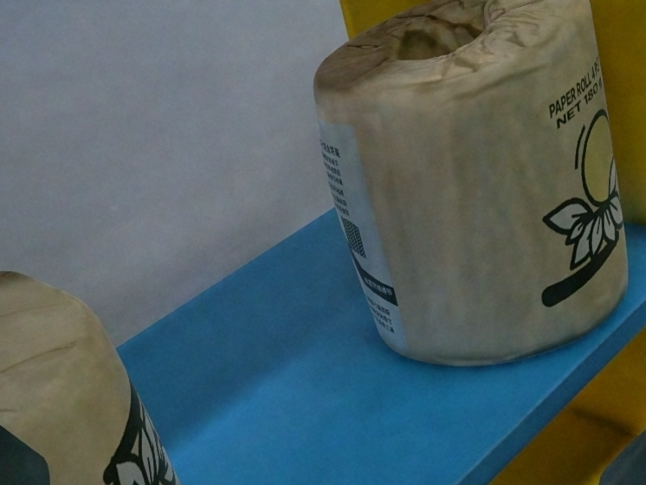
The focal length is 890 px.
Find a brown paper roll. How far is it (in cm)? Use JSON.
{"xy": [448, 133], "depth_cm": 29.1}
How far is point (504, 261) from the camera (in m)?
0.317
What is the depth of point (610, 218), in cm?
33.8
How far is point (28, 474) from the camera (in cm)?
9.9
